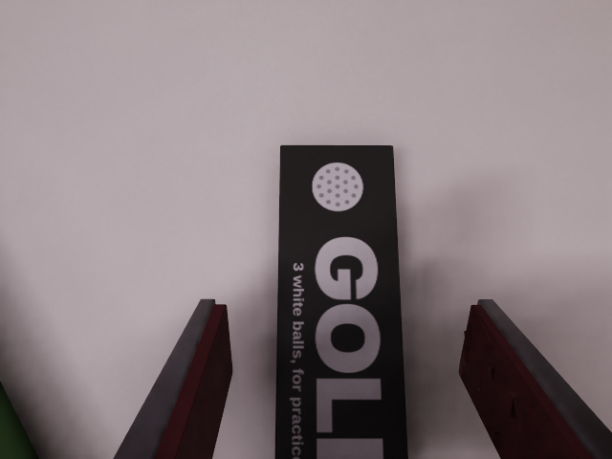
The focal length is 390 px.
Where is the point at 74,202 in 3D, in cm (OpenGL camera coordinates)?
(-10.2, 1.2, -17.3)

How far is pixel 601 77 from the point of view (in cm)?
18.9

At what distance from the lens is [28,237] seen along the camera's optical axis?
170 millimetres

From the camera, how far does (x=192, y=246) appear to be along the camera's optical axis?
0.17 meters

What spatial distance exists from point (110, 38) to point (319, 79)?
0.10 metres

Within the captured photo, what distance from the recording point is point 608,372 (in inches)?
6.34

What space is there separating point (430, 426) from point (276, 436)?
70mm

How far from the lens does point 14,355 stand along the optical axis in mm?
160

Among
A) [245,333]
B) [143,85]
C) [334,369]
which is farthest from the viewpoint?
[143,85]

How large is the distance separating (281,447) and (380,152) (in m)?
0.10

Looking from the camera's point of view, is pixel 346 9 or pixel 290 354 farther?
pixel 346 9

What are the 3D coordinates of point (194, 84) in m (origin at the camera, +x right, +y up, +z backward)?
(-0.052, 0.068, -0.184)

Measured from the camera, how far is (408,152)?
0.591 ft

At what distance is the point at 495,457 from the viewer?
0.15 m

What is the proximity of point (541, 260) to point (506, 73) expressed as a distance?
91 mm

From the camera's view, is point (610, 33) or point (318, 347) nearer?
point (318, 347)

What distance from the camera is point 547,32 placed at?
19.4cm
